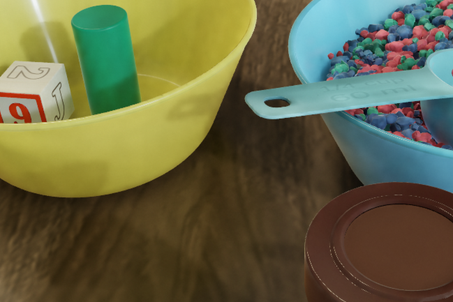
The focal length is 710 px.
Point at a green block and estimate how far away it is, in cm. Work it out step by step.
Location: (107, 21)
Edge pixels: (79, 63), (133, 51)
Span in pixels = √((133 - 79)² + (63 - 51)²) = 55 px
Real span ≈ 2.8 cm
Distance from the camera = focal length × real span / span in pixels = 710 × 2.8 / 55 = 36.1 cm
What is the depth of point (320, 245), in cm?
15.8
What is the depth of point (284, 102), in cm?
39.9
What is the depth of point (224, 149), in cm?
36.8
